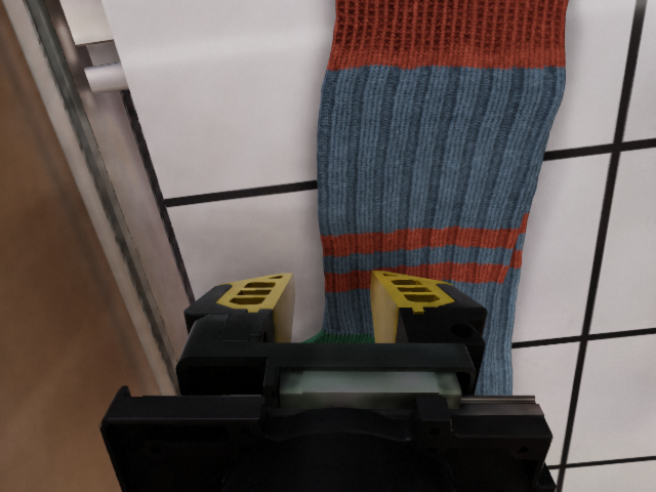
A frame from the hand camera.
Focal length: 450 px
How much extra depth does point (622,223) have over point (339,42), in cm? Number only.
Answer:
4.5
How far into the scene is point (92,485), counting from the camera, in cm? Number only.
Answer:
24.7
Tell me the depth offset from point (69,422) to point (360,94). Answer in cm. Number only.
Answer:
-6.6
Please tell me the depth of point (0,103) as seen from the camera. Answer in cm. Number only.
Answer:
21.2
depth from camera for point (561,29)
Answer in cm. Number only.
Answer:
15.8
